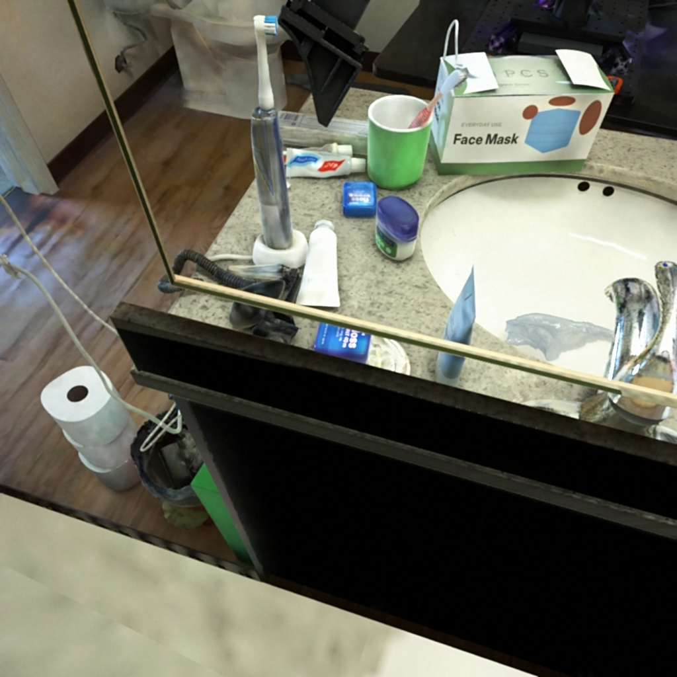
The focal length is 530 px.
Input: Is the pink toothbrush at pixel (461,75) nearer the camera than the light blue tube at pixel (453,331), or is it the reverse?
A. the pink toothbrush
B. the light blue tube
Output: B
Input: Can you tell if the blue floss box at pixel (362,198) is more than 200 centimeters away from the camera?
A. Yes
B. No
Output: B
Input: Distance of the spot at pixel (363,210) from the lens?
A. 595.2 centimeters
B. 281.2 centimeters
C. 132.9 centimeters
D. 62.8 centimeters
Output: D
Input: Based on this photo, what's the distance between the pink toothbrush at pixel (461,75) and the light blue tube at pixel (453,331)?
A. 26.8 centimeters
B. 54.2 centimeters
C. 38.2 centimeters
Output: A
